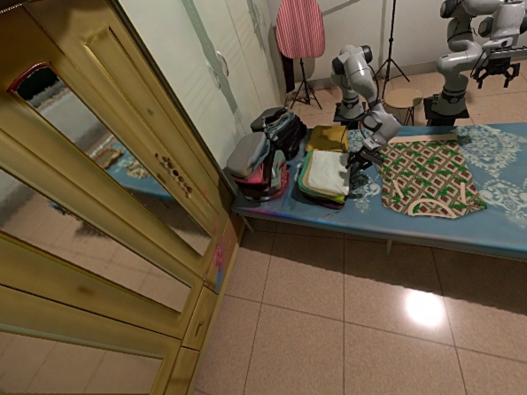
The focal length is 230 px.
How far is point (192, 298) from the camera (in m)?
1.313
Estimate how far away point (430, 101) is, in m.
1.693
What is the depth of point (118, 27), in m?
0.919
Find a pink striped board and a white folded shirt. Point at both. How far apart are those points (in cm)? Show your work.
Pink striped board: pixel (297, 37), depth ≈ 228.3 cm
White folded shirt: pixel (330, 170), depth ≈ 140.0 cm
Gap across the image ≈ 128.0 cm
Depth gap = 228.3 − 140.0 = 88.3 cm
Total distance = √(gap across the image² + depth gap²) = √(128.0² + 88.3²) = 155.5 cm
